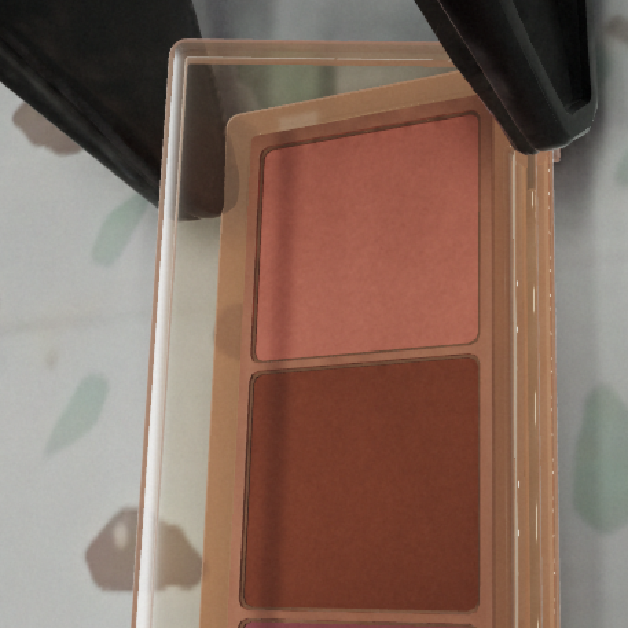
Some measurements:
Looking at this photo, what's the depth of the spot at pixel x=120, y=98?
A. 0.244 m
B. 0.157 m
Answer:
B
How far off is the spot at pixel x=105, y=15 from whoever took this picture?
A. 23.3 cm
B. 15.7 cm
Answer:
B
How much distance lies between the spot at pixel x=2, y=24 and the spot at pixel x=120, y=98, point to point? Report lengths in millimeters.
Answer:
19 mm
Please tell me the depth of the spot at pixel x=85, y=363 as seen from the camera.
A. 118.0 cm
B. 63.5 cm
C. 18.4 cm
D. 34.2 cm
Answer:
C
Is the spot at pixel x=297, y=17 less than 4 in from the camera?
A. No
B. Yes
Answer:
A
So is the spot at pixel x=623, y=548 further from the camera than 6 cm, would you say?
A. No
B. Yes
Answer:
B
